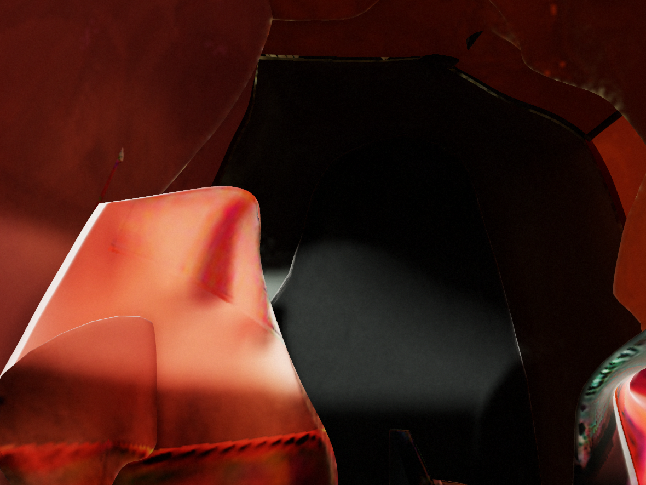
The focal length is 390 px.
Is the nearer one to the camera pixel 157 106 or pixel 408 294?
pixel 157 106

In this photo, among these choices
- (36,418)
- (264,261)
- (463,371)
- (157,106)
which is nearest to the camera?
(36,418)

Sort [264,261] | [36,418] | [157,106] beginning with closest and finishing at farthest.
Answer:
[36,418] → [157,106] → [264,261]

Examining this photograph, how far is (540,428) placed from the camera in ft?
0.686

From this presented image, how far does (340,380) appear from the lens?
169 mm

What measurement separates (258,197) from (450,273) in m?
0.112

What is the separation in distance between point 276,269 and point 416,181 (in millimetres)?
89

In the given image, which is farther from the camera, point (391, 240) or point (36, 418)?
point (391, 240)

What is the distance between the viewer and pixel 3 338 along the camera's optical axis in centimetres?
12.8

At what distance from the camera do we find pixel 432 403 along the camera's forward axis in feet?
0.553

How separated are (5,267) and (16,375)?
8.1 centimetres

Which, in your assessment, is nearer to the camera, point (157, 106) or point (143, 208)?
point (143, 208)

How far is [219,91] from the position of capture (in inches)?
6.91

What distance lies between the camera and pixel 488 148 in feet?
0.753

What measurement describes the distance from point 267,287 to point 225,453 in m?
0.128

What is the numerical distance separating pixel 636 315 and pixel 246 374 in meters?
0.142

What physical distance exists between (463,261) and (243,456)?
0.417 feet

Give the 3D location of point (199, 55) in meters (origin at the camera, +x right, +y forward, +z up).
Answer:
(-0.048, 0.153, 0.073)

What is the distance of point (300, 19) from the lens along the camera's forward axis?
0.180 m

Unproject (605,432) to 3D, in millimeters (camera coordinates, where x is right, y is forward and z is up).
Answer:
(74, 103, -50)

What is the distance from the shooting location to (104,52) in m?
0.121

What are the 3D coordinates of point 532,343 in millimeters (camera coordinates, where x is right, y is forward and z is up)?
(114, 215, -55)

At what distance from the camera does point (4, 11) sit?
0.099 metres
